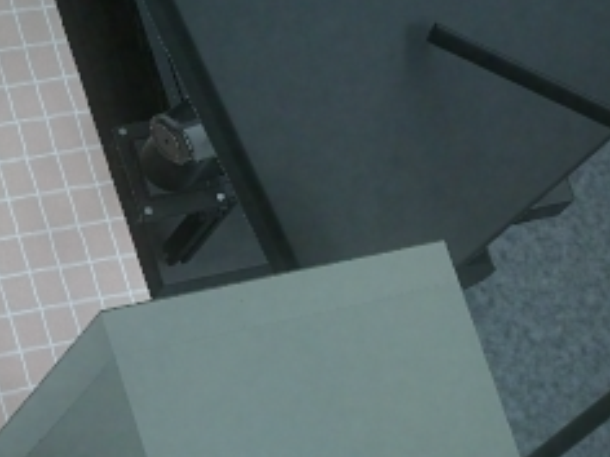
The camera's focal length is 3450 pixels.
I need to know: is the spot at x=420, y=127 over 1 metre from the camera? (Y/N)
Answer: Y
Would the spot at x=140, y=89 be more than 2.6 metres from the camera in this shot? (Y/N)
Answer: Y
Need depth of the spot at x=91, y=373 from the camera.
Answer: approx. 2.96 metres
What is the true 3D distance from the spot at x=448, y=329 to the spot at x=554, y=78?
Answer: approx. 0.30 metres
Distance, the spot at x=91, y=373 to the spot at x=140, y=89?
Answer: approx. 1.74 metres
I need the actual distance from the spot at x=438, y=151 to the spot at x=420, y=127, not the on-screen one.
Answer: approx. 0.03 metres
